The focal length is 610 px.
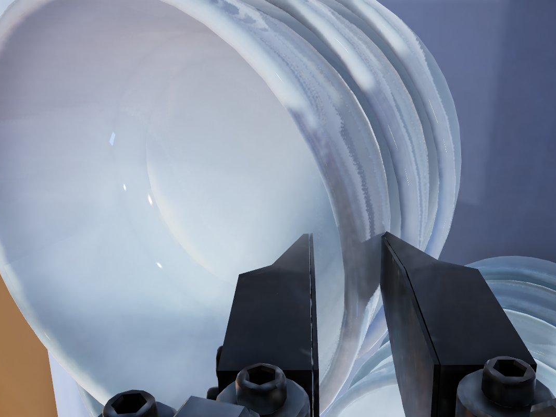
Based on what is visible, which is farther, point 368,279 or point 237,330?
point 368,279

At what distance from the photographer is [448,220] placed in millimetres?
157

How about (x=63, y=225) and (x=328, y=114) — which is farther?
(x=63, y=225)

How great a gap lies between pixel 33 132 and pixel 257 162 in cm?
6.1

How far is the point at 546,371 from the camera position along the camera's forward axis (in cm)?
20.3

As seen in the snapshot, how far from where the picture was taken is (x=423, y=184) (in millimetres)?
139

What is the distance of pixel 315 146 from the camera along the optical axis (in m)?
0.104

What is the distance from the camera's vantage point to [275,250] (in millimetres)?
177

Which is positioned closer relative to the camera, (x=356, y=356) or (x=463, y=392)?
(x=463, y=392)

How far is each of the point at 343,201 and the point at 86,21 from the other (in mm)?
80

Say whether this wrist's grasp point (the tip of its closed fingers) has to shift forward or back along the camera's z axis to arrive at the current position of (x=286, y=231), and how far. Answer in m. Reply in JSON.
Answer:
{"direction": "forward", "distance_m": 0.041}

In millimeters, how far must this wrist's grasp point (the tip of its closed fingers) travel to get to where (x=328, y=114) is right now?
34

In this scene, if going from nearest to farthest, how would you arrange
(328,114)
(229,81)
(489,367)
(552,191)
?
(489,367) → (328,114) → (229,81) → (552,191)

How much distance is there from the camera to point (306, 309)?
0.085m

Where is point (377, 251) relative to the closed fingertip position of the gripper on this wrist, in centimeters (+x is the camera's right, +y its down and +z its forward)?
(0.5, 0.1, -1.5)

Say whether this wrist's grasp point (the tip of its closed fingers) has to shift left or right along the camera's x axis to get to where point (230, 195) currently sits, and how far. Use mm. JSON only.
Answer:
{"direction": "left", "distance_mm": 28}

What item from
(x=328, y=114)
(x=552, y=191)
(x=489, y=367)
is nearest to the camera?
(x=489, y=367)

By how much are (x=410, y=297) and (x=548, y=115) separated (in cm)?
22.6

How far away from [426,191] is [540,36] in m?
0.168

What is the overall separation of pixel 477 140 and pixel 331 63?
0.148 m

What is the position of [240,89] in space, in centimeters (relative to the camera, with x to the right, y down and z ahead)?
(-1.0, -3.2, 16.4)

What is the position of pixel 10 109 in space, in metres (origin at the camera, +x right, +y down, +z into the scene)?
(-0.069, -0.025, 0.158)

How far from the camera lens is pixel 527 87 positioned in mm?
280

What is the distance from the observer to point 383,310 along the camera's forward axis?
14.3 cm

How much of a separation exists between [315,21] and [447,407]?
8.4 centimetres

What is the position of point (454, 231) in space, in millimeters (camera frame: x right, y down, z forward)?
(92, 12, 320)

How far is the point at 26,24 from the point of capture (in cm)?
13.6
